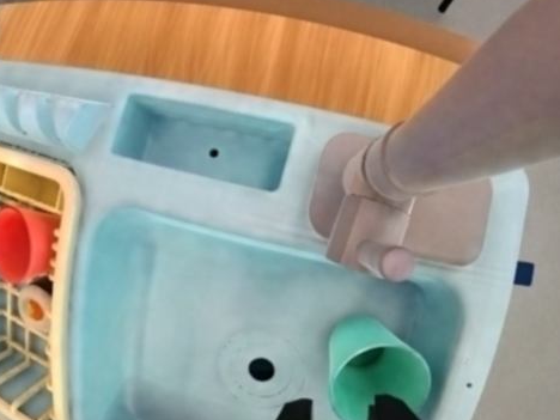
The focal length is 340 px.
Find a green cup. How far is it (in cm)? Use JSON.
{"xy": [351, 395], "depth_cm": 16.6}
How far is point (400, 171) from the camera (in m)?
0.081
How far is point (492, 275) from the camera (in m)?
0.163
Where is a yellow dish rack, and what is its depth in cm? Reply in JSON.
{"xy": [62, 188], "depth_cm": 14.1}
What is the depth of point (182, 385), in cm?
19.6
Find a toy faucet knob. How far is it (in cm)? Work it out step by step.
Pixel: (360, 237)
Opposite edges: (365, 273), (388, 204)
Apparent size = sqrt((388 - 365)**2 + (273 - 204)**2) = 73 px
Physical size ~ 2.4 cm
Depth = focal length * physical size / apparent size = 340 * 2.4 / 73 = 11.2 cm
